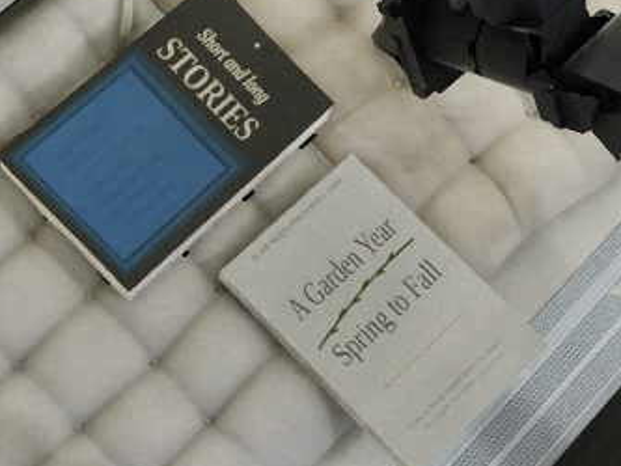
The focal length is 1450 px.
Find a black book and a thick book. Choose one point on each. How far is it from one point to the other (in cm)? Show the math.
Black book: at (146, 153), depth ≈ 106.4 cm
Thick book: at (358, 276), depth ≈ 107.1 cm
Offset in the image plane ≈ 18.1 cm
Depth offset = 107.1 − 106.4 = 0.7 cm
Total distance = √(offset in the image plane² + depth offset²) = √(18.1² + 0.7²) = 18.1 cm
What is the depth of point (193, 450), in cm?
103.4
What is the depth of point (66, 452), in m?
1.023
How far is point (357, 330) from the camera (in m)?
1.059
